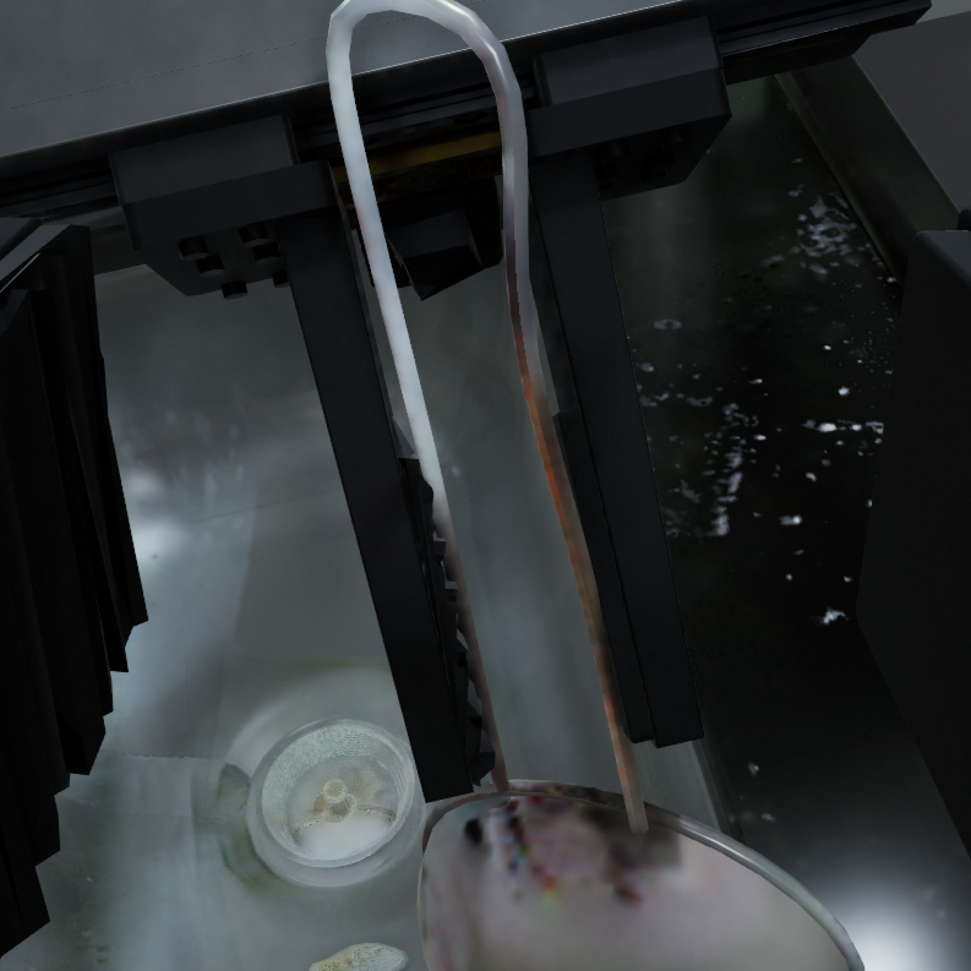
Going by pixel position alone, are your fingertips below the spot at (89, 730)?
No.

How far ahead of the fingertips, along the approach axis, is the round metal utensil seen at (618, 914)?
6.1 cm.

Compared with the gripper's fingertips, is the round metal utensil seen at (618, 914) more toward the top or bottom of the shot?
Bottom.

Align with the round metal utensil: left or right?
Right.

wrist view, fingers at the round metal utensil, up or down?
Down.

